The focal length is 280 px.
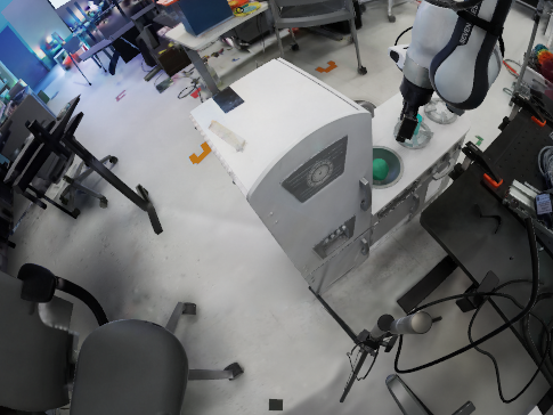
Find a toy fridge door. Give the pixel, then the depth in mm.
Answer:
[309, 213], 556 mm

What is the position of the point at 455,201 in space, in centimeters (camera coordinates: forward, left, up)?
(46.0, -33.8, 1.1)

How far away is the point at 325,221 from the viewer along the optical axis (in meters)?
0.62

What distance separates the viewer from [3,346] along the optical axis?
0.52 meters

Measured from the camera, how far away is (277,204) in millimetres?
473

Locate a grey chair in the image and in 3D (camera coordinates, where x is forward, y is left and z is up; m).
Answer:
(39, 363), at (0.629, 0.822, -0.549)

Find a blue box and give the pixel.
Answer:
(206,17)

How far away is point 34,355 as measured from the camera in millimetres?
625

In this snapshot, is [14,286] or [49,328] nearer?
[14,286]

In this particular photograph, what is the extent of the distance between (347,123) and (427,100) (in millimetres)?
236

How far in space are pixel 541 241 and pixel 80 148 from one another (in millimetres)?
1639

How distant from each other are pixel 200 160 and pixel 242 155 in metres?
1.33

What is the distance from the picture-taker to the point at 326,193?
0.54 meters

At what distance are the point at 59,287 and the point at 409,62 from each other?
3.835 ft

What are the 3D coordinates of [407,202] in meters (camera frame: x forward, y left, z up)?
(0.894, -0.447, 0.016)

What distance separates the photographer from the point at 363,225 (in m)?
0.78

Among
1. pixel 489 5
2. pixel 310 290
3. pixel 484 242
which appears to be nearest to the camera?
pixel 489 5

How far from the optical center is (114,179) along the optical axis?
4.337 ft

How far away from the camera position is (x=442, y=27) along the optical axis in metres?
0.34

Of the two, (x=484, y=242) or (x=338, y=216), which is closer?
(x=484, y=242)
